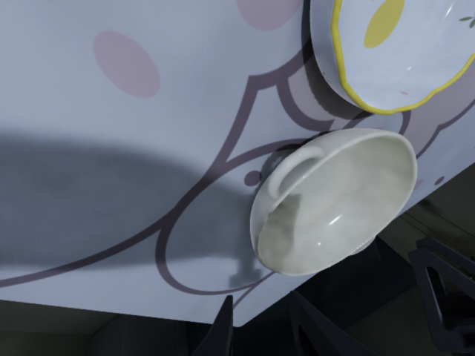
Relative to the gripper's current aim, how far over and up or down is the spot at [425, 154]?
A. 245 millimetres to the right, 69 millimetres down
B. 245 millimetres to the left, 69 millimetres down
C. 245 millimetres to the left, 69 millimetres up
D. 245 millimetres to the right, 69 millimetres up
D. 245 millimetres to the right, 69 millimetres up
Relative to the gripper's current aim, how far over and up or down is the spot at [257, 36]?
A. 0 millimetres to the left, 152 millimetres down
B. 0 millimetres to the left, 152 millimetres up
B. 0 millimetres to the left, 152 millimetres up
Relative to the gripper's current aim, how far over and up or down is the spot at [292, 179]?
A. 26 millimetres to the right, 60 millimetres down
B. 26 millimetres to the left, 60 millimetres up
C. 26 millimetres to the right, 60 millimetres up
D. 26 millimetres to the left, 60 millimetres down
C. 26 millimetres to the right, 60 millimetres up
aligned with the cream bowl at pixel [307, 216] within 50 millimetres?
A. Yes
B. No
B. No
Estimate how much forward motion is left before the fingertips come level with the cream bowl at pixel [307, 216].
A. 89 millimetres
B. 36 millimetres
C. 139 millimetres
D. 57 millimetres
C. 139 millimetres
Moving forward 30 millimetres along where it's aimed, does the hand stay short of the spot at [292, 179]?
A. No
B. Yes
B. Yes
